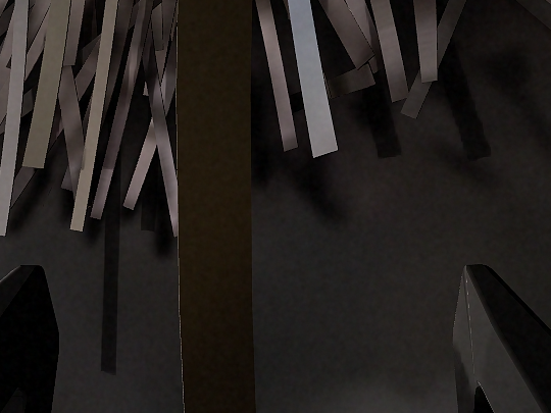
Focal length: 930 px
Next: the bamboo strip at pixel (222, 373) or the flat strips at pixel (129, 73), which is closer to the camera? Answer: the bamboo strip
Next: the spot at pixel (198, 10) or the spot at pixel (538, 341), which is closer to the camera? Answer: the spot at pixel (538, 341)
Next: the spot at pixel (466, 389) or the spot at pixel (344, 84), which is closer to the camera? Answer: the spot at pixel (466, 389)
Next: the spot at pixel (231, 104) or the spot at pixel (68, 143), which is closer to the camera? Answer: the spot at pixel (231, 104)
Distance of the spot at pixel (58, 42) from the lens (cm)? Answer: 48.7 centimeters
